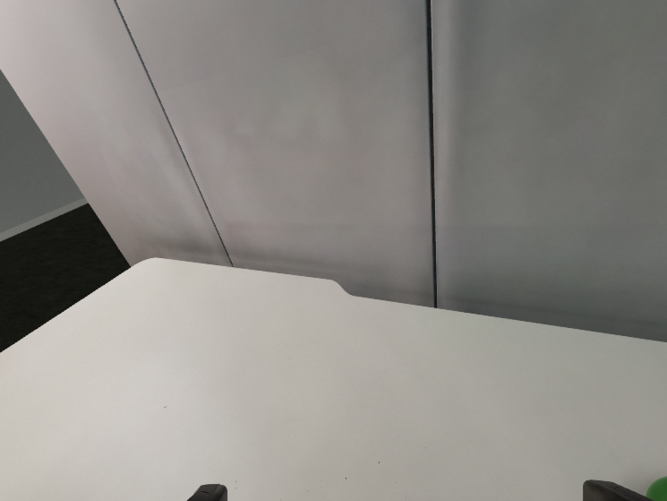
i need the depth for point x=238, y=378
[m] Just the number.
0.352
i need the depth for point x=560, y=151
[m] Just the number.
0.303
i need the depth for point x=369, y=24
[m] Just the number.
0.311
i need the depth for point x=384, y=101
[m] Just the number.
0.341
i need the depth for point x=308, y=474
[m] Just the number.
0.252
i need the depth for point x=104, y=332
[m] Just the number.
0.479
